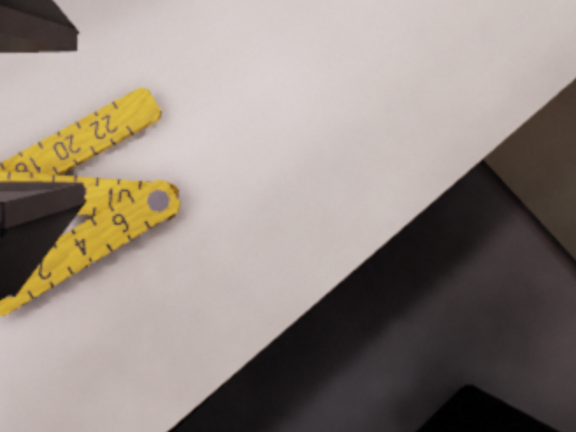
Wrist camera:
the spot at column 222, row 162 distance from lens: 275mm
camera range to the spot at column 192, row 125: 276mm
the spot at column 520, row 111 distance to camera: 284mm
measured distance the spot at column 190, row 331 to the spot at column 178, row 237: 45mm
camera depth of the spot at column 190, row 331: 266mm
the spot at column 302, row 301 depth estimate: 269mm
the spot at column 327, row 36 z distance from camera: 284mm
